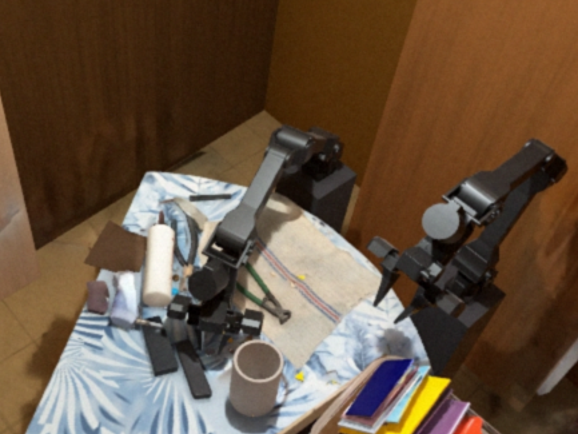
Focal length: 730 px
[request] Which of the spot at (477, 196) and the spot at (190, 249) is at the front, depth-wise?
[reply] spot at (477, 196)
[request] How far is the tile at (341, 423) from where the picture was taken? I need it in m. Just the number.
[reply] 1.28
[request] is the camera less than 0.8m away from the grey vase at (255, 358)
[reply] no
[request] How far off is the spot at (305, 126) from whoever took this picture? I need it in m. Just the number.
[reply] 2.96
[request] Is the camera more than 2.2m away from the spot at (357, 136)?
[reply] yes
[request] what is distance between the grey vase at (255, 358) and the tile at (341, 423)
I need it in m. Just the number.
[reply] 0.20
